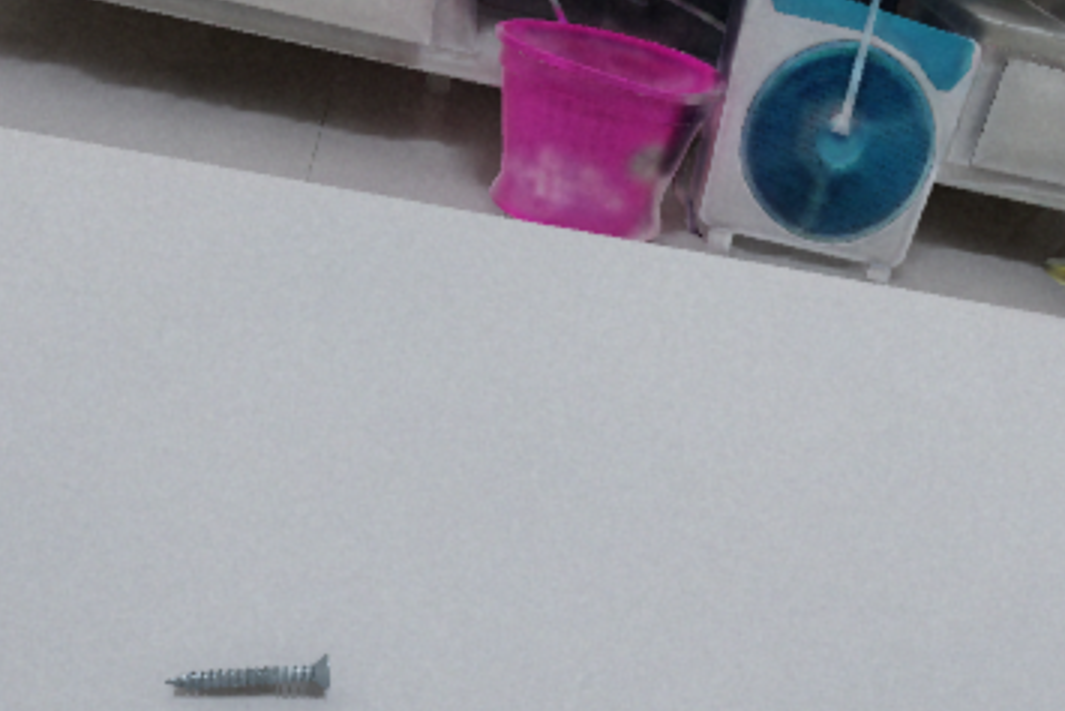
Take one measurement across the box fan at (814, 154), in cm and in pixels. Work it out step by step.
Actual size ~ 33.5 cm
Opposite edges: (785, 245), (863, 3)
Size in the image = sqrt((863 - 785)**2 + (245 - 3)**2) = 254 px
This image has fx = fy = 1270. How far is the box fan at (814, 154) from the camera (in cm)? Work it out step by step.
Distance from the camera = focal length * actual size / size in the image = 1270 * 33.5 / 254 = 167.5 cm
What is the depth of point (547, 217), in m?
1.672
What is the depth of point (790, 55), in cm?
170.4
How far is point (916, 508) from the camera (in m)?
0.363
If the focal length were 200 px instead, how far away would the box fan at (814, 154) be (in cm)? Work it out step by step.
Distance from the camera = focal length * actual size / size in the image = 200 * 33.5 / 254 = 26.4 cm
